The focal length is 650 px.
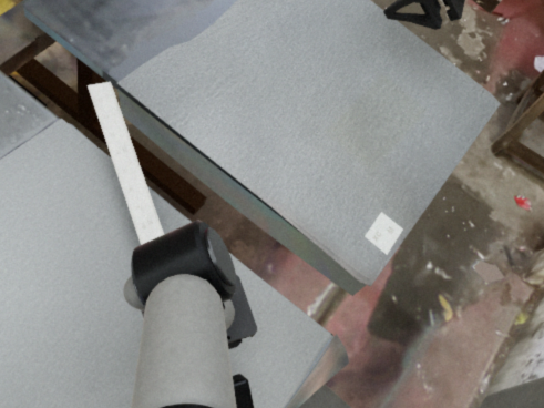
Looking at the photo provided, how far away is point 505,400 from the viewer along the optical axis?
708 millimetres

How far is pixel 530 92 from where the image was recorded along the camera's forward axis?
2153mm

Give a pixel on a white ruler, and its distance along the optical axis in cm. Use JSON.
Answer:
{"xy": [105, 103], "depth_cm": 82.8}

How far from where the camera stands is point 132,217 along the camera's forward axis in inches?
30.35

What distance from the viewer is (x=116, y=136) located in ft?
2.66

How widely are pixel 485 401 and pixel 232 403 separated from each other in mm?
488

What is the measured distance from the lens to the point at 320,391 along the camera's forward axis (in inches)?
58.79

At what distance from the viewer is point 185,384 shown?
0.36 m

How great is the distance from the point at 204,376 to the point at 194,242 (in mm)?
117

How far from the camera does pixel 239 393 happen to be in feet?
1.97

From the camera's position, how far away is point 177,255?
457 mm

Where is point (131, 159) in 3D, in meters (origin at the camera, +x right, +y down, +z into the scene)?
(-0.172, -0.054, 0.803)

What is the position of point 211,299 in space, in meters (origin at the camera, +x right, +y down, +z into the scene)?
(-0.040, 0.064, 0.431)
